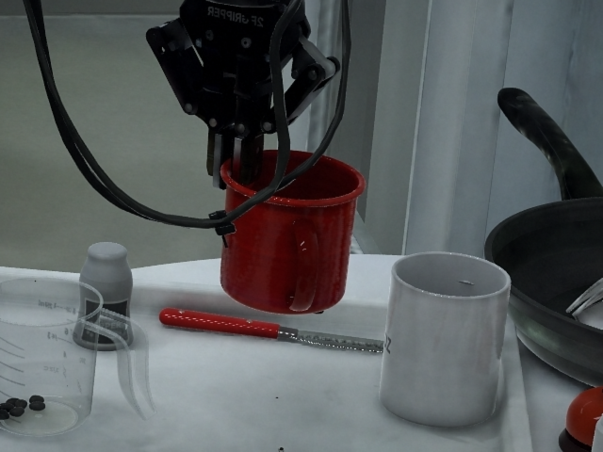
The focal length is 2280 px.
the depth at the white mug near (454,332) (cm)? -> 151 cm
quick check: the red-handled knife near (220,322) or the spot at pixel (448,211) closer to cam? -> The red-handled knife near (220,322)
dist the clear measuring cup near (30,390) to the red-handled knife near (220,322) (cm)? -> 23 cm
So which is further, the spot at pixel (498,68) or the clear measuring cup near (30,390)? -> The spot at pixel (498,68)
